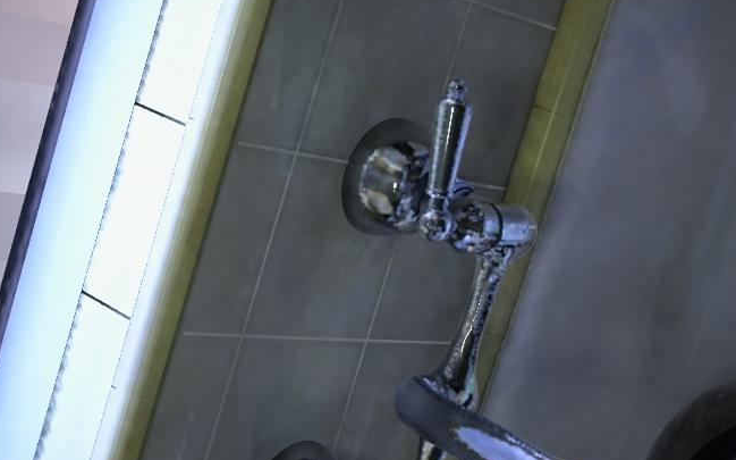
Say the depth of the faucet lever at (428, 224). Tell me briefly.
Answer: The faucet lever at (428, 224) sits about 810 millimetres away.
Q: distance between the spot at (622, 198) and the faucet lever at (428, 224)? Tell me briefly.
Answer: I'd say 279 millimetres.
How far into the scene is the spot at (246, 220), counting from the camera? Tell me briefly.
Answer: Its depth is about 852 millimetres.
Tell me which of the spot at (228, 317) and the spot at (644, 165) is more distant from the lens. Tell me briefly.
Answer: The spot at (644, 165), I'd say.
Which is nearer in depth, the spot at (476, 55) or the spot at (226, 72)? Tell me briefly.
Answer: Going with the spot at (226, 72).
closest to cam between the spot at (622, 198) and the spot at (188, 319)? Tell me briefly.
Answer: The spot at (188, 319) is the nearer one.
